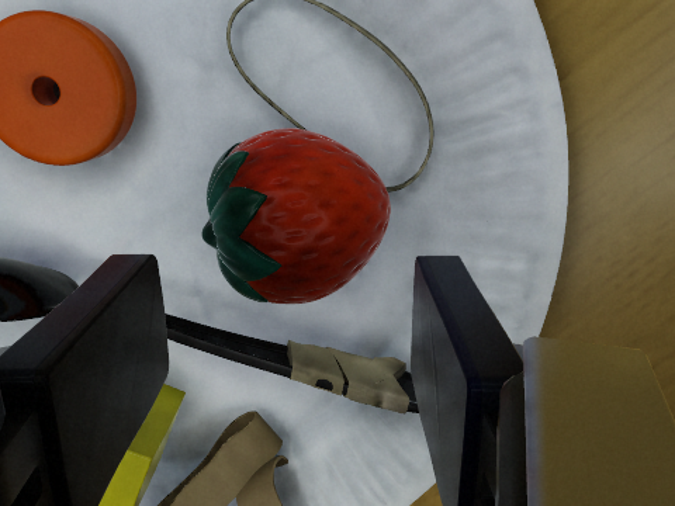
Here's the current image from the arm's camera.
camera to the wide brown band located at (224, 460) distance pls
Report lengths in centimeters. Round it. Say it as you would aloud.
Seventeen centimetres

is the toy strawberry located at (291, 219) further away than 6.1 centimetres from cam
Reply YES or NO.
YES

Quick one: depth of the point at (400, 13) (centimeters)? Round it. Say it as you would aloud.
Fourteen centimetres

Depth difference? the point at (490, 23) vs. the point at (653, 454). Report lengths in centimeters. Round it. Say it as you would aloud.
Ten centimetres

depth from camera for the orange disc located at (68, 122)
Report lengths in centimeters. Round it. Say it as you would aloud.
Fourteen centimetres

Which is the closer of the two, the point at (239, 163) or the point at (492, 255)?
The point at (239, 163)

